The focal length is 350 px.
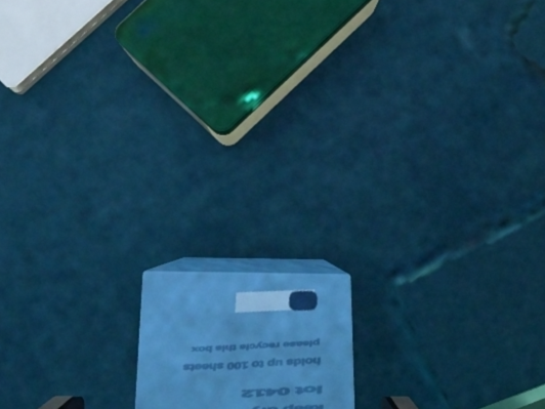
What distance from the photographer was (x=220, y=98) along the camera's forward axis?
15.0 centimetres

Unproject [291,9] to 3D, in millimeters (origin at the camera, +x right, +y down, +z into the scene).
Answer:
(9, -88, 153)

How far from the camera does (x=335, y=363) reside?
117 millimetres

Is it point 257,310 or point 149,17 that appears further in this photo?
point 149,17

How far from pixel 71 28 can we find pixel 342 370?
200mm

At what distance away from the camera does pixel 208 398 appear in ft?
0.380

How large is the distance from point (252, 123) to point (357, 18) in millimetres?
72

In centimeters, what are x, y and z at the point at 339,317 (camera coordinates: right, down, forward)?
(2.2, 3.7, 11.8)

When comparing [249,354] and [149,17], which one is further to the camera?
[149,17]

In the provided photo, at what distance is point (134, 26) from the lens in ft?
0.498

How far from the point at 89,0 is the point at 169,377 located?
18.2cm

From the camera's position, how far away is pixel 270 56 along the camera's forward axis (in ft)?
0.496

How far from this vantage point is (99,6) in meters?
0.173

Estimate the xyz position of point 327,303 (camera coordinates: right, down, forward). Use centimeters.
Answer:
(1.8, 3.3, 11.8)

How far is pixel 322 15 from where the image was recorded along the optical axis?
15.2cm

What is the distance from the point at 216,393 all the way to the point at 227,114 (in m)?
0.106

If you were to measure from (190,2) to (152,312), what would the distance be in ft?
0.434

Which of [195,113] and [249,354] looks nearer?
[249,354]

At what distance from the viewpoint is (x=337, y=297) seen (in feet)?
0.387

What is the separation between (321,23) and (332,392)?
0.484ft

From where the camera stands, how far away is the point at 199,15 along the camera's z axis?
0.152 metres
